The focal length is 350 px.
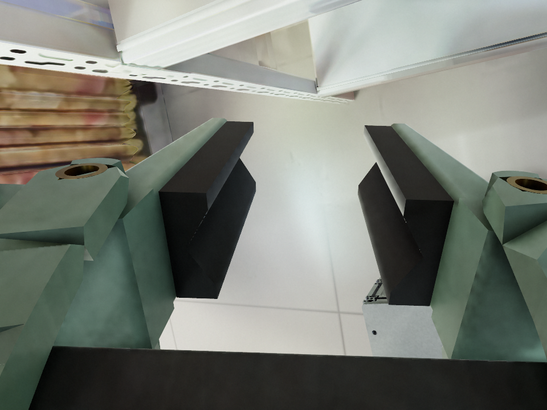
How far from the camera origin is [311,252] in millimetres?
1149

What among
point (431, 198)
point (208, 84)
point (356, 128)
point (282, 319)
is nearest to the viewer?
point (431, 198)

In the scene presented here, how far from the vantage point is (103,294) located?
0.169ft

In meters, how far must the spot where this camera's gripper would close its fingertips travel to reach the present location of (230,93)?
1.15

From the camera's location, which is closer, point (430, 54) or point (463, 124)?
point (430, 54)

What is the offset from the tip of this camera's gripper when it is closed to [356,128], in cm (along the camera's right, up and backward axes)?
(22.9, 20.5, -88.6)

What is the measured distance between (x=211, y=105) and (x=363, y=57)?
66.5 centimetres

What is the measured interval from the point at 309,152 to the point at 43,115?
0.67 meters

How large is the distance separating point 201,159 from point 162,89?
137.7cm

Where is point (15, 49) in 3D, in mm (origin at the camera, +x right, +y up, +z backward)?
(-198, 120, -293)

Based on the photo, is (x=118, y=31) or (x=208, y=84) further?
(x=208, y=84)

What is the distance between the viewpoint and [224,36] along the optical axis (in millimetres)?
316

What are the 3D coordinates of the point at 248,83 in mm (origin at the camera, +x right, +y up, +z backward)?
(-37, 185, -542)

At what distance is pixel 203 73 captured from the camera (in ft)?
1.50

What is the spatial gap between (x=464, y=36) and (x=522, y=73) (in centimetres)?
28.9

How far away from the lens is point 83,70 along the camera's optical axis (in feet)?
1.21

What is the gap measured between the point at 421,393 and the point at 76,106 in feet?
3.49

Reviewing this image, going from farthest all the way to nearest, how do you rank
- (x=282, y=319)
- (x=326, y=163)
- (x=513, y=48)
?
(x=282, y=319) → (x=326, y=163) → (x=513, y=48)

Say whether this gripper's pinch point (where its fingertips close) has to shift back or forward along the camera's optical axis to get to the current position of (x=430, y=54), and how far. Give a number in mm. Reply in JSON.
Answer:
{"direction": "forward", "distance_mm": 527}

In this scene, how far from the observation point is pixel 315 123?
41.36 inches

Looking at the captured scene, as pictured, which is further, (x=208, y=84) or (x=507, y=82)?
(x=507, y=82)

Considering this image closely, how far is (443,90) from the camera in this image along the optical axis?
85.6cm

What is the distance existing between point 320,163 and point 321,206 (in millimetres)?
134

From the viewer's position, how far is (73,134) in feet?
3.01

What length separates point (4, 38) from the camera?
27.8 cm

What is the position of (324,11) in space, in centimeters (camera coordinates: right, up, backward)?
(4.2, 15.9, -28.7)

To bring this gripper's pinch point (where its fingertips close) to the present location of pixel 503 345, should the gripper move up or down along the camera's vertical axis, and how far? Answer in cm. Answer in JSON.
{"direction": "down", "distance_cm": 3.4}
